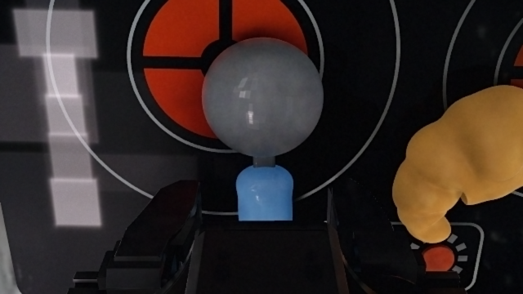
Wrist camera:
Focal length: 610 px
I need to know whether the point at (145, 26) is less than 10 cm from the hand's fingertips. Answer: Yes
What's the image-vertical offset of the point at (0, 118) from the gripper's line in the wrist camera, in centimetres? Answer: up 2.7
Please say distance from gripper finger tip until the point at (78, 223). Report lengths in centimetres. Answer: 6.4
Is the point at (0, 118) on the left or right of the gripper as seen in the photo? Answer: left
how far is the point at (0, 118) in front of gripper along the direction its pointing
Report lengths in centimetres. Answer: 0.9
